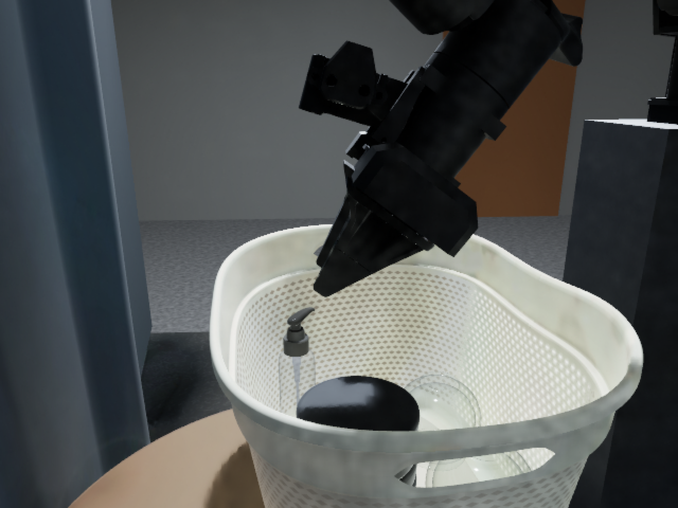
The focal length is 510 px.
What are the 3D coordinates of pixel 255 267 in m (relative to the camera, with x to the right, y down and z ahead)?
(-0.089, 0.014, 0.548)

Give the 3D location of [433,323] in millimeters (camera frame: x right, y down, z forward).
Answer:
(110, 80, 596)

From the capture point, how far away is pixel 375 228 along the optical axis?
299 millimetres

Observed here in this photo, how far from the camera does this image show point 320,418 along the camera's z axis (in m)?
0.313

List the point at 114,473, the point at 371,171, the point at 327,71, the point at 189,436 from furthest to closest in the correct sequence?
the point at 189,436 → the point at 114,473 → the point at 327,71 → the point at 371,171

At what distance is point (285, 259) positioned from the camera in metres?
0.578

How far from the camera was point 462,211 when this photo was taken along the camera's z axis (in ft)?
0.787

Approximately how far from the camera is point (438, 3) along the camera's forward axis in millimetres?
256

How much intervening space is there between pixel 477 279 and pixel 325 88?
340 millimetres

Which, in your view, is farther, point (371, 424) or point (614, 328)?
point (614, 328)

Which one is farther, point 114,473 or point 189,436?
point 189,436

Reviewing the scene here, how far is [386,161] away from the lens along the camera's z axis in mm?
234

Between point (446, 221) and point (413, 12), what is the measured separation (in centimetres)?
11.3

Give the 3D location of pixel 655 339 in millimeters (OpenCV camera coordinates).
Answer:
(278, 75, 452)

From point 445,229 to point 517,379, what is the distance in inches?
11.23

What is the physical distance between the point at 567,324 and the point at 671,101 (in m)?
0.224

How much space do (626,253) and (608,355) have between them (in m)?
0.143

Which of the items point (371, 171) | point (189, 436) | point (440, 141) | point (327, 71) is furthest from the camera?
point (189, 436)

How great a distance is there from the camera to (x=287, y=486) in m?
0.299

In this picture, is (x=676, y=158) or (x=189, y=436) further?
(x=189, y=436)

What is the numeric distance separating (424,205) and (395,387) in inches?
6.07

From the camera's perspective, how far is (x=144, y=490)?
499 mm

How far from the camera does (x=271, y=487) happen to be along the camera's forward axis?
321mm
